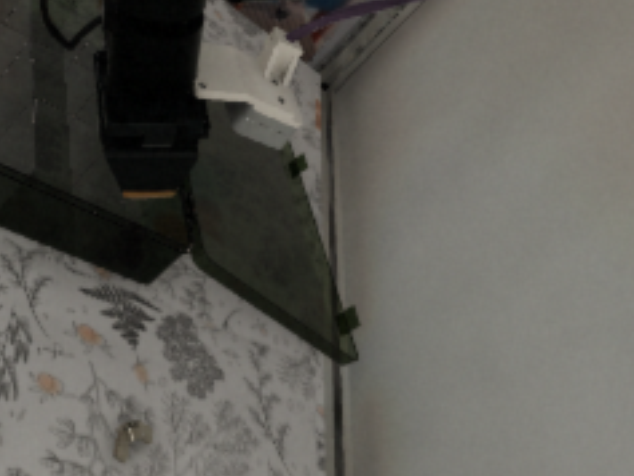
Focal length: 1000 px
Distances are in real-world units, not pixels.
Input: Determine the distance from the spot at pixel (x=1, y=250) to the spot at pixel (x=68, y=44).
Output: The 3D distance between the spot at pixel (x=1, y=250) and the spot at pixel (x=68, y=44) comes to 14.0cm.
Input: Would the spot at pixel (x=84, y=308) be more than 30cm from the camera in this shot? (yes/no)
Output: Yes
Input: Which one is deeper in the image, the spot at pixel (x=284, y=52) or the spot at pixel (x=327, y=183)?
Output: In this photo, of the spot at pixel (x=327, y=183) and the spot at pixel (x=284, y=52), the more distant one is the spot at pixel (x=327, y=183).
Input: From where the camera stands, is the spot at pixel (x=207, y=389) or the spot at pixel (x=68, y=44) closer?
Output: Between the spot at pixel (x=207, y=389) and the spot at pixel (x=68, y=44), the one more in the foreground is the spot at pixel (x=68, y=44).
